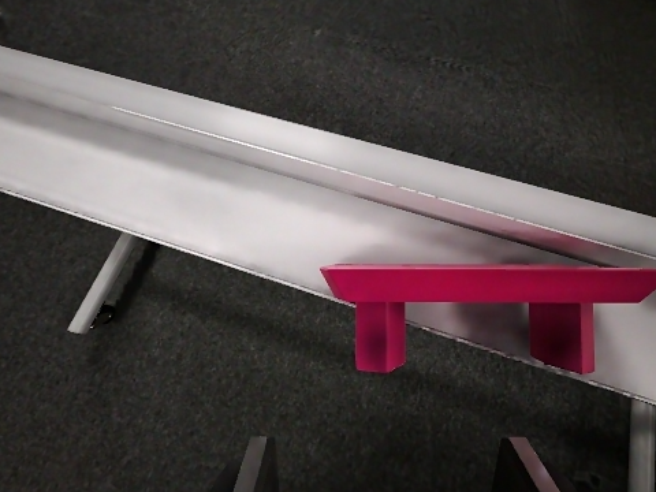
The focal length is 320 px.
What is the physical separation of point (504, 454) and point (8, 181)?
0.322 meters

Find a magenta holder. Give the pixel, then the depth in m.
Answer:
[570, 291], 0.128 m

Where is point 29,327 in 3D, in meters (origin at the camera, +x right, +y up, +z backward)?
(-0.788, -0.215, -0.881)

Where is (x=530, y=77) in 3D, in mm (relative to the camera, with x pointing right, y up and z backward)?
(698, 579, -1045)

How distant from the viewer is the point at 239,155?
21.6 cm

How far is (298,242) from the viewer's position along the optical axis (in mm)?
202

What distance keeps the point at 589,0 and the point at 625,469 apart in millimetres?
1541

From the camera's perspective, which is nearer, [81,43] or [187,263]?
[187,263]

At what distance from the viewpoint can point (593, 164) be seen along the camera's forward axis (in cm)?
92.8

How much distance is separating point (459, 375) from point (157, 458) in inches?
29.45

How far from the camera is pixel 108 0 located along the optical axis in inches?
49.96

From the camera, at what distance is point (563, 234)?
6.67 inches

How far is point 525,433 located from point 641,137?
976mm

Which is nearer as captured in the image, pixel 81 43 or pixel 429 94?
pixel 429 94

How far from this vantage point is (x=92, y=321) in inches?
31.33

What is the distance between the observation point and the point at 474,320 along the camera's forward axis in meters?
0.180

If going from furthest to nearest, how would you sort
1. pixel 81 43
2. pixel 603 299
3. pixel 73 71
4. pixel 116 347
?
1. pixel 81 43
2. pixel 116 347
3. pixel 73 71
4. pixel 603 299

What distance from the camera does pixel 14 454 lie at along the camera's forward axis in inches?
30.97
